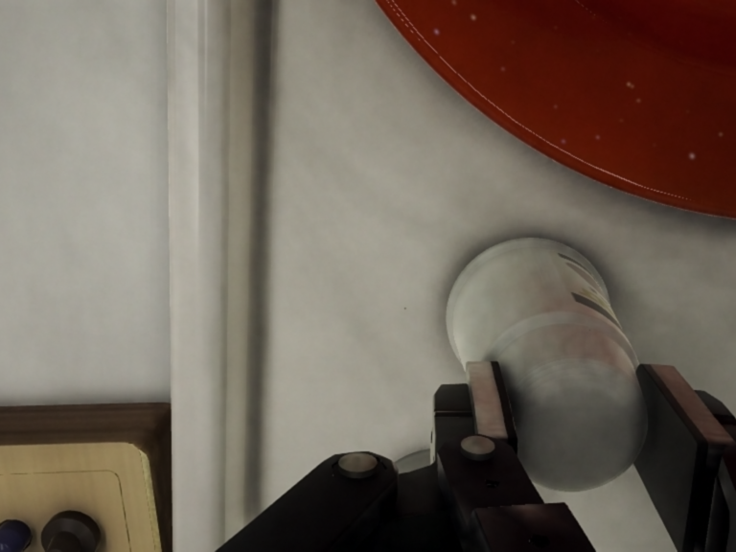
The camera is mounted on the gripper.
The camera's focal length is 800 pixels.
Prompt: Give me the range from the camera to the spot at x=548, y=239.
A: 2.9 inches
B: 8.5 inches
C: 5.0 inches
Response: B: 8.5 inches

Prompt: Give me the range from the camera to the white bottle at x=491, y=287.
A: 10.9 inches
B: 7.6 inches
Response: B: 7.6 inches

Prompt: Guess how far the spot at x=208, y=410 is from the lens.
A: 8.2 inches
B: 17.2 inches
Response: A: 8.2 inches

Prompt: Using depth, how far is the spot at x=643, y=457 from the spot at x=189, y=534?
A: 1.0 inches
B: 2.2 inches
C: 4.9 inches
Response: C: 4.9 inches

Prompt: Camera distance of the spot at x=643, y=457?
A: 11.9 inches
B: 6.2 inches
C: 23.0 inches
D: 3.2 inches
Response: B: 6.2 inches

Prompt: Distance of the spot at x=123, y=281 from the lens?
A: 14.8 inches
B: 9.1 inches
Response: B: 9.1 inches

